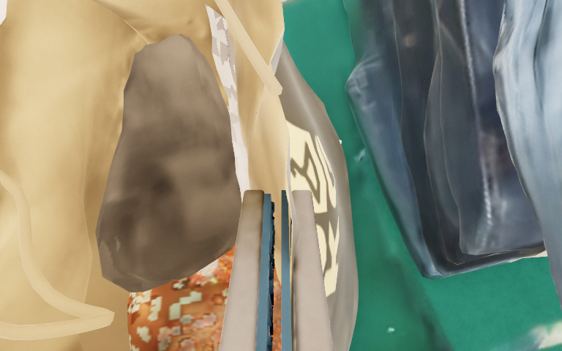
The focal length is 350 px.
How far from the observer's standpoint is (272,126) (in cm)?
10.4

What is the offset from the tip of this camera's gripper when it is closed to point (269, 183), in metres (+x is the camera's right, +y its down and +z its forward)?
(-0.003, -0.009, 0.014)

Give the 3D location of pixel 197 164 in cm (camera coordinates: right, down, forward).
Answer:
(-4.1, -0.6, 17.7)

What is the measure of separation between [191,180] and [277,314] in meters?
0.09

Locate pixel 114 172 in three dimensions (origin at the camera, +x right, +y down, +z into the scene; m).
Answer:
(-0.085, -0.002, 0.181)

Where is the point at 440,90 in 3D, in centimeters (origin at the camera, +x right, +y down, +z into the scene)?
(10.7, -5.7, 23.9)

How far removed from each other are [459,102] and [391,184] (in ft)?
0.40

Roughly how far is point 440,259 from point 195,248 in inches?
8.72

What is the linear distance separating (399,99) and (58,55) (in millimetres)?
273

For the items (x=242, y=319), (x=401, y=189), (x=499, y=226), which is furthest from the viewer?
(x=401, y=189)

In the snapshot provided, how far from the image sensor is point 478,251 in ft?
0.79

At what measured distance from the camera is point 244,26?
0.12 meters

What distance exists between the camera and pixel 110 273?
7.04 inches

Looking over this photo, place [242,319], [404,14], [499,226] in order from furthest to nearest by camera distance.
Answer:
[404,14], [499,226], [242,319]

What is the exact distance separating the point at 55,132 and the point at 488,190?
0.24 metres

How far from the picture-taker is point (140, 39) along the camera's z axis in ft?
0.68

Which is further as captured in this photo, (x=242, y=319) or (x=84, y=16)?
(x=84, y=16)

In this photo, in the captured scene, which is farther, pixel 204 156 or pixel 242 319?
pixel 204 156

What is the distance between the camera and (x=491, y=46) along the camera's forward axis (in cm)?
21.5

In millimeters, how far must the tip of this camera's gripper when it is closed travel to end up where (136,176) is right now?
99

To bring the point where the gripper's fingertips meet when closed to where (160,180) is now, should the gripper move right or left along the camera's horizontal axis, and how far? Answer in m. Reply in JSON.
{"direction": "left", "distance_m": 0.059}

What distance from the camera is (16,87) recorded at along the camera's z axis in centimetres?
12.7

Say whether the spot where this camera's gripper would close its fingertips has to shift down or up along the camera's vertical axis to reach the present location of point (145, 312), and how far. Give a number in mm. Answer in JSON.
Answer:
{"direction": "down", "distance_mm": 67}

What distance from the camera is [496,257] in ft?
1.00

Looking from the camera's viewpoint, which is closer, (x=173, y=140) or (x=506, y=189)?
(x=173, y=140)

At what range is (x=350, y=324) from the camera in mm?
299

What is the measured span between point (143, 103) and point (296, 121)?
0.08 meters
